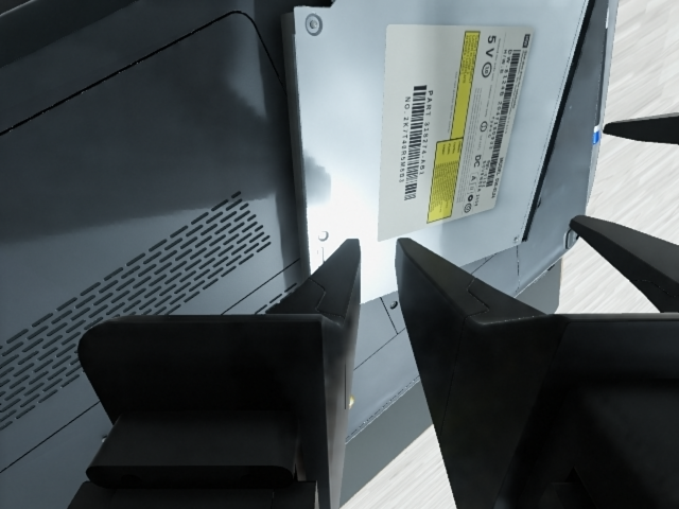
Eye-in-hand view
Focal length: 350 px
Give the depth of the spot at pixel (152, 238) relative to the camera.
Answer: 111 millimeters.
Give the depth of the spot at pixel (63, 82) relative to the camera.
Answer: 85 millimeters.
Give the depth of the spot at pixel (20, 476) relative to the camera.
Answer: 123 millimeters.
